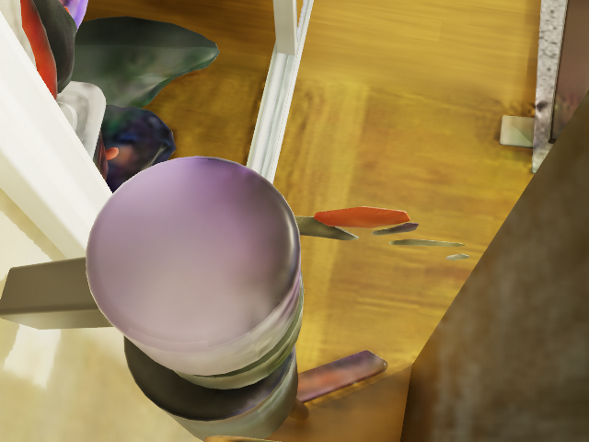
Prompt: Point column 265, row 147 vs point column 277, row 273, which is nearer the lens?
Response: Looks like point column 277, row 273.

Prompt: how far away is the purple cylinder located at column 220, row 251 from the camera in this shot
Use m. Round it.
Response: Looks like 0.3 meters.

Prompt: At what distance from the camera does point column 404, row 265 appear, in m? Round it.
Response: It's roughly 2.0 meters from the lens.

